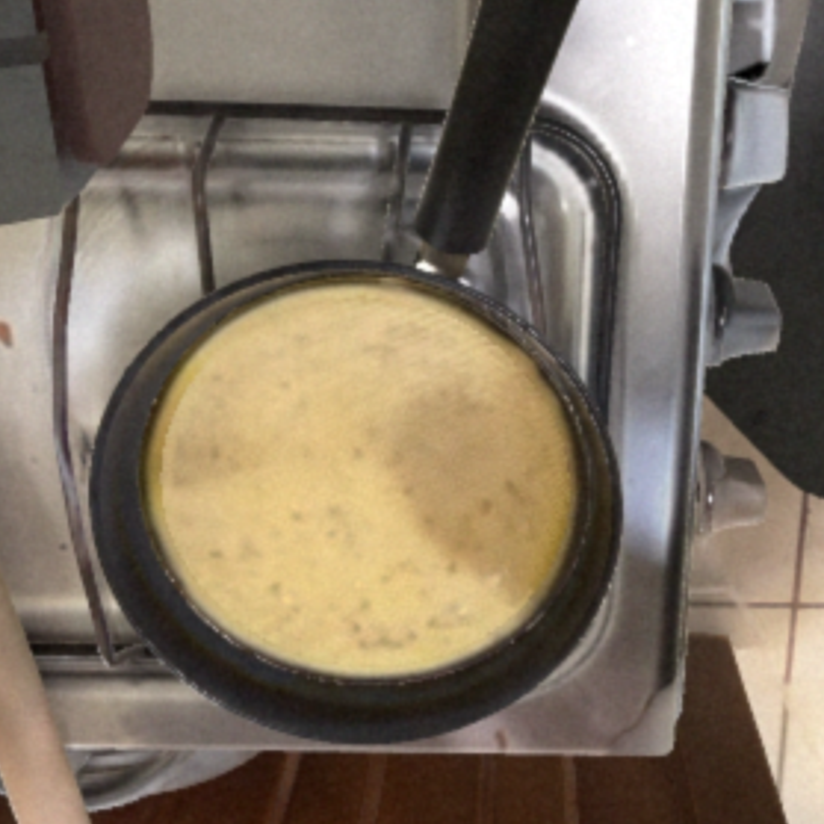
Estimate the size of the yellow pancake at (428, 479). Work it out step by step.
Physical size ≈ 12.2 cm
Edge pixels: (139, 479), (589, 479)
Size in the image = 589 - 139 = 450 px
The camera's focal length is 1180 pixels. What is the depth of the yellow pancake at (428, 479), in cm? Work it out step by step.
Distance from the camera = focal length · physical size / size in the image = 1180 · 12.2 / 450 = 32.0 cm
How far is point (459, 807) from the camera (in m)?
1.015
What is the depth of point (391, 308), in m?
0.308
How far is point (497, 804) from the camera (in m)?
1.000
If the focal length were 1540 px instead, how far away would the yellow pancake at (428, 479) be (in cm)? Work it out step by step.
Distance from the camera = focal length · physical size / size in the image = 1540 · 12.2 / 450 = 41.8 cm
